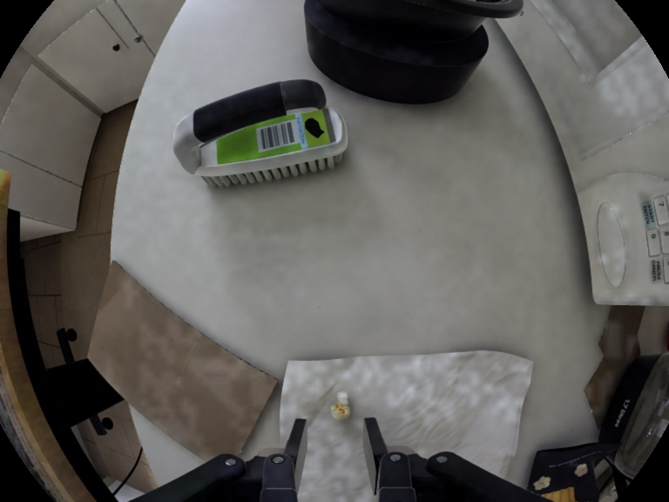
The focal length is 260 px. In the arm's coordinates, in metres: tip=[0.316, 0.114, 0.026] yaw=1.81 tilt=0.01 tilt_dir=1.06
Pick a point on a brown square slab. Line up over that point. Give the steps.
Brown square slab: pixel (223, 403)
Going straight down, the gripper lands at: (335, 417)
Gap right in the image ≈ -0.078 m
Gap up in the image ≈ 0.001 m
Image right, in the arm's axes = (cos(yaw), sin(yaw)) = (cos(1.81), sin(1.81)) = (-0.237, 0.972)
Image up, in the arm's axes = (-sin(yaw), cos(yaw)) = (-0.972, -0.237)
Move = gap right * image right + gap up * image up = -0.078 * (-0.237, 0.972) + 0.001 * (-0.972, -0.237) = (0.018, -0.076) m
New position = tip + move = (0.316, 0.114) + (0.018, -0.076) = (0.334, 0.038) m
Distance to move = sqrt(0.018^2 + (-0.076)^2) = 0.078 m
Lined up already (within 0.02 m)? 0.078 >= 0.02, so no
